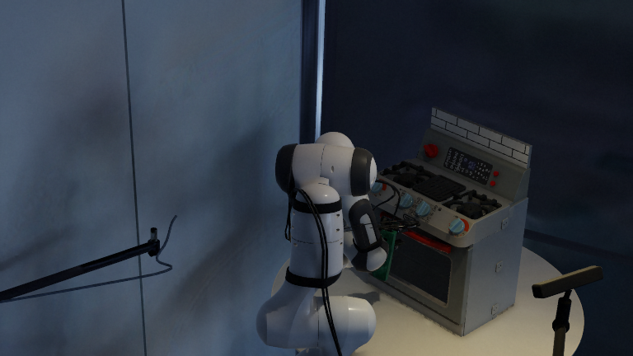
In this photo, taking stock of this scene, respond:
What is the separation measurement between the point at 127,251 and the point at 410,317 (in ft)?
2.901

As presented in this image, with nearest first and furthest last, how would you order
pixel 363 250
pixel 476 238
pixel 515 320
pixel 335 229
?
pixel 335 229 < pixel 363 250 < pixel 476 238 < pixel 515 320

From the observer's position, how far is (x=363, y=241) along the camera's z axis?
7.798 feet

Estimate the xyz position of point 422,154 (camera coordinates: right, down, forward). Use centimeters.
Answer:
(31.2, -6.9, 296.5)

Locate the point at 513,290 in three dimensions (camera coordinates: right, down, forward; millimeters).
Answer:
(572, 326, 2917)

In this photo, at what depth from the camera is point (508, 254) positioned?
9.248 ft

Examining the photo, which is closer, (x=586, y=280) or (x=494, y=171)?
(x=586, y=280)

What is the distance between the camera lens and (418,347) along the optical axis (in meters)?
2.761

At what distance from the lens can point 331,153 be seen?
2.112m

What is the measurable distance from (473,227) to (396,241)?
0.744 ft

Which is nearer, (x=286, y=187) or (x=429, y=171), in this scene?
(x=286, y=187)

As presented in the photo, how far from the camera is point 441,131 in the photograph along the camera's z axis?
294.2 cm

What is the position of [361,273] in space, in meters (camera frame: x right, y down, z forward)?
(0.138, 0.292, 3.086)

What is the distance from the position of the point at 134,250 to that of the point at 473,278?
0.921 m

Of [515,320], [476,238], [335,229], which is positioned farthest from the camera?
[515,320]

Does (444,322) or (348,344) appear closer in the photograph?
(348,344)

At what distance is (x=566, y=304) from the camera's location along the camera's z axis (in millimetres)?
2152

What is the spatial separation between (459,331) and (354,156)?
90.3 centimetres

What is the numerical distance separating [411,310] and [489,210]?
1.374 ft

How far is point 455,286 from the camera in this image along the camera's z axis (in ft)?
8.997

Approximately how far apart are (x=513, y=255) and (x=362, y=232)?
26.19 inches

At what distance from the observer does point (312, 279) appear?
81.38 inches

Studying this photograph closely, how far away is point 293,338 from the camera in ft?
6.887
